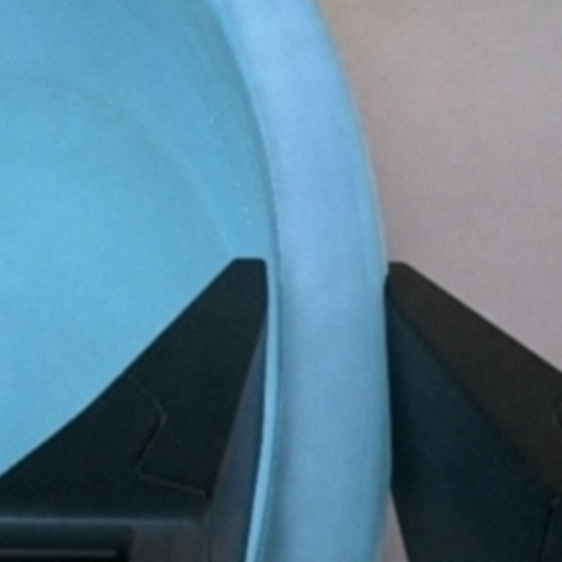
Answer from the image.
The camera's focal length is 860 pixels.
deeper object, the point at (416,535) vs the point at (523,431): The point at (416,535)
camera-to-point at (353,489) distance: 90mm
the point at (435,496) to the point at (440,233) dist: 191mm
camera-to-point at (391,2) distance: 292mm
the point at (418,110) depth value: 279mm
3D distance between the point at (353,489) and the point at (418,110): 208mm
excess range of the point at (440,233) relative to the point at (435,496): 185mm
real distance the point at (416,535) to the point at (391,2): 238mm
